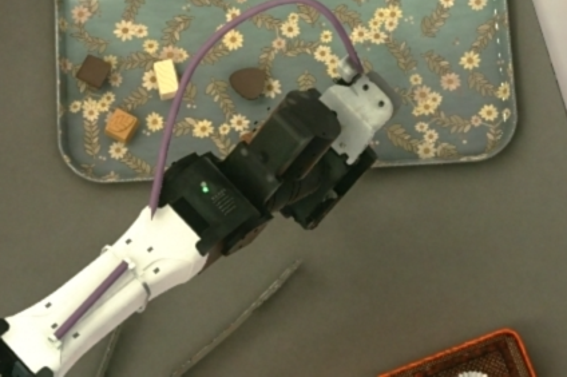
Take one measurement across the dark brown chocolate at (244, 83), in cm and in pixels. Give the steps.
Real span ~ 3.4 cm
Opposite edges: (230, 83), (264, 83)
Apparent span = 264 - 230 = 34 px
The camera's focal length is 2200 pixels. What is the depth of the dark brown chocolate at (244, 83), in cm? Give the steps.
Distance = focal length * real span / apparent span = 2200 * 3.4 / 34 = 220.0 cm
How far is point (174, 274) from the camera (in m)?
1.78
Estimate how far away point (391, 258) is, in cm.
212.5
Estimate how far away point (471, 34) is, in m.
2.19
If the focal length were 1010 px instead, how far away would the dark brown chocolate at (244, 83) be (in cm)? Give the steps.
Distance = focal length * real span / apparent span = 1010 * 3.4 / 34 = 101.0 cm
